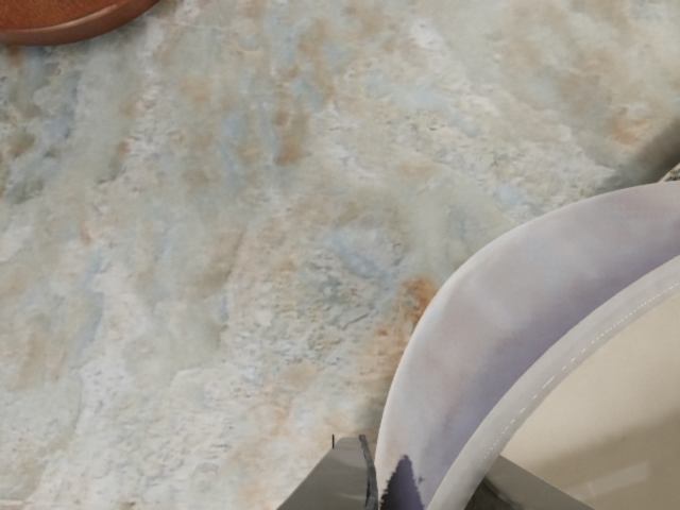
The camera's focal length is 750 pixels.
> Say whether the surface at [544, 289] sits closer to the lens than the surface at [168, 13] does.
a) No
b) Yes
b) Yes
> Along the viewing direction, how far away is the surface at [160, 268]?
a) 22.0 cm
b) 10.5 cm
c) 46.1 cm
a) 22.0 cm
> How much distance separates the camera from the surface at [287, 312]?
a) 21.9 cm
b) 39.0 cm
a) 21.9 cm
